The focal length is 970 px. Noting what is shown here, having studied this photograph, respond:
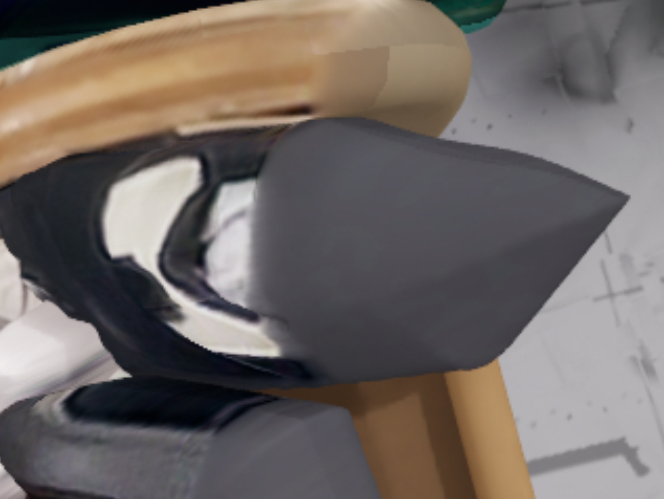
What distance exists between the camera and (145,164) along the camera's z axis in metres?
0.231

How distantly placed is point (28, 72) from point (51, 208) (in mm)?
36

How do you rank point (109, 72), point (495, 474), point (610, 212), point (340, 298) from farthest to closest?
point (495, 474)
point (610, 212)
point (340, 298)
point (109, 72)

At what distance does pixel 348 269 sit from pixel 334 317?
0.056 ft

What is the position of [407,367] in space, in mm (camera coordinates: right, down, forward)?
(24, 37, 306)

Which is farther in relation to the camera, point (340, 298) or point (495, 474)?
point (495, 474)

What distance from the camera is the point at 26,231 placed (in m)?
0.241

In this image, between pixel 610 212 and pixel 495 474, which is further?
pixel 495 474

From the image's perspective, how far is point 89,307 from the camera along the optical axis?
258 mm

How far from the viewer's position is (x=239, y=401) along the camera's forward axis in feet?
0.866

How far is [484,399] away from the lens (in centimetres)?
36.4

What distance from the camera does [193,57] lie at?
22.9 cm

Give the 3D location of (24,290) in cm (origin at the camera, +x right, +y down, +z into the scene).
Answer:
(-9.4, 1.2, 29.9)

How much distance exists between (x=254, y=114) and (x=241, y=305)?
4.7 centimetres

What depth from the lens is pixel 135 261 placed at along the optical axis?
0.231m

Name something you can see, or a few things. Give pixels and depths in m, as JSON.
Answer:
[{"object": "dark grey shoes", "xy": [183, 284], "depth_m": 0.236}]

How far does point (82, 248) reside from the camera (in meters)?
0.237

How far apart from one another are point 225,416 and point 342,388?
5.06 inches
